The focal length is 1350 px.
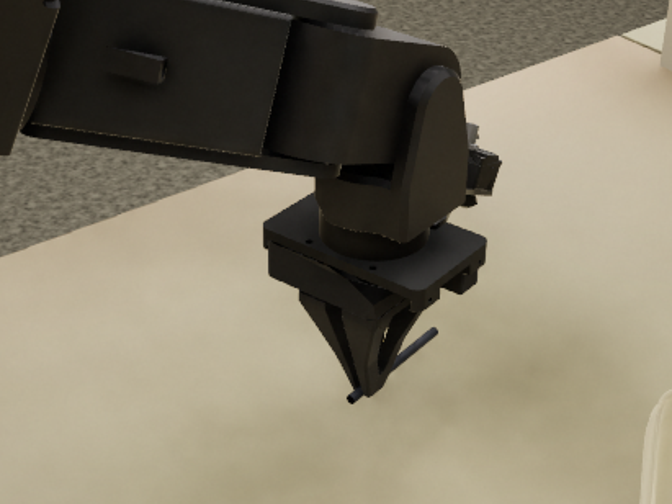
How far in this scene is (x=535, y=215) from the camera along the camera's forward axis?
0.968 metres

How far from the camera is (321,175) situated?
1.964ft

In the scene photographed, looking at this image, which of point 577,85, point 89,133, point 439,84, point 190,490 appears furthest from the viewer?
point 577,85

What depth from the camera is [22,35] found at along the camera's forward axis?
1.618 ft

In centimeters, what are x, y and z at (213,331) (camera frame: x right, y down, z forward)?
(-7.7, 5.0, 84.3)

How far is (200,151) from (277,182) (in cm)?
43.5

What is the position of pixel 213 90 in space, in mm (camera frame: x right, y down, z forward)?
(-50, -66, 556)

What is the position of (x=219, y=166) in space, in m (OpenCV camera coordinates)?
(-0.221, -0.163, 2.570)

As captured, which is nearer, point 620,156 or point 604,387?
point 604,387

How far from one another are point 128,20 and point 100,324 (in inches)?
13.81

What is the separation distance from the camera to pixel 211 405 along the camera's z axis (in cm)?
78.1

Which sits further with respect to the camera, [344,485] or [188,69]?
[344,485]

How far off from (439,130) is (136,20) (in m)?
0.167

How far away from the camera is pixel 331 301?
68.6cm

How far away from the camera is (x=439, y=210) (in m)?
0.662

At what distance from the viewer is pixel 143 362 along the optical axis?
81.5 cm

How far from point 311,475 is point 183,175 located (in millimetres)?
1845

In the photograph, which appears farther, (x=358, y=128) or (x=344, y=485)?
(x=344, y=485)

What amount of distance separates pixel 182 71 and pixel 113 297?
35.2 centimetres

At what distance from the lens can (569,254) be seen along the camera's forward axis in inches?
36.37

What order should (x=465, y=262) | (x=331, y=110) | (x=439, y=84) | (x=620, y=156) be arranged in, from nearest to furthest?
1. (x=331, y=110)
2. (x=439, y=84)
3. (x=465, y=262)
4. (x=620, y=156)

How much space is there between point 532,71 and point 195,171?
1.441 meters

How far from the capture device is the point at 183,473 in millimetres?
731
